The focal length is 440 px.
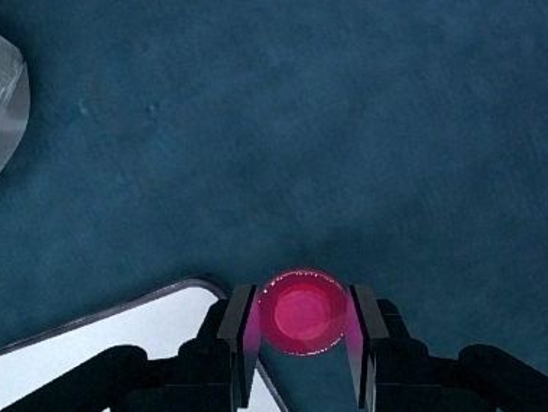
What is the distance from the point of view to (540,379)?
0.075 meters

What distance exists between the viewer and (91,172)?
171mm

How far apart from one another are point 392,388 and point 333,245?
10.0 cm

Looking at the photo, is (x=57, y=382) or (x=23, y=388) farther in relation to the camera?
(x=23, y=388)

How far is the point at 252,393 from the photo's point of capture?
7.20 inches

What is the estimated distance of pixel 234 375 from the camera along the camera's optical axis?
10.0cm

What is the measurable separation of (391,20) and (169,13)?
83mm

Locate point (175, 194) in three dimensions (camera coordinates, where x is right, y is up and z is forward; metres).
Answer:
(-0.038, 0.004, 0.170)

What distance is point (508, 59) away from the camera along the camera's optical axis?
150 millimetres

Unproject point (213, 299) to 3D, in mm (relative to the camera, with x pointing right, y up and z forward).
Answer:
(-24, -37, 173)

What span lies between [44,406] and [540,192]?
184mm

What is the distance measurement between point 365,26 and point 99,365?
13.9 cm

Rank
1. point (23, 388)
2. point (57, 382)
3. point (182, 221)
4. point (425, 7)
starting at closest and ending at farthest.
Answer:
point (57, 382)
point (425, 7)
point (182, 221)
point (23, 388)

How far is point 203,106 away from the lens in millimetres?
162

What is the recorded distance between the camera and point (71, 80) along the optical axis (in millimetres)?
163

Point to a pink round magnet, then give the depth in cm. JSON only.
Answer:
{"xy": [317, 304], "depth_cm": 13.5}

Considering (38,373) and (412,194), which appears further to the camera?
(38,373)

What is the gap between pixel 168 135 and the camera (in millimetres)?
165
